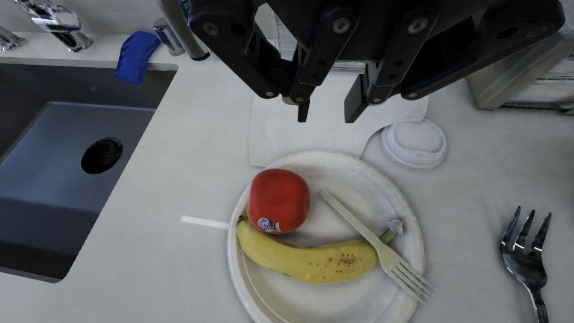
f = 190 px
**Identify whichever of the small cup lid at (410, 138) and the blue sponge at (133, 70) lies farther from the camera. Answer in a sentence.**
Checking the small cup lid at (410, 138) against the blue sponge at (133, 70), the farther from the camera turns out to be the blue sponge.

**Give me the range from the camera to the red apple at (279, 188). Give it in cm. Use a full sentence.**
The camera's distance to the red apple at (279, 188) comes out to 20.2 cm.

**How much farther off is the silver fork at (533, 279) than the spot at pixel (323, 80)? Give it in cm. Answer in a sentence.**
The silver fork at (533, 279) is more remote from the camera than the spot at pixel (323, 80) by 11.4 cm.

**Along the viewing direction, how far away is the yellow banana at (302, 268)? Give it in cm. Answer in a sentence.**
Looking through the camera, the yellow banana at (302, 268) is about 20.4 cm away.

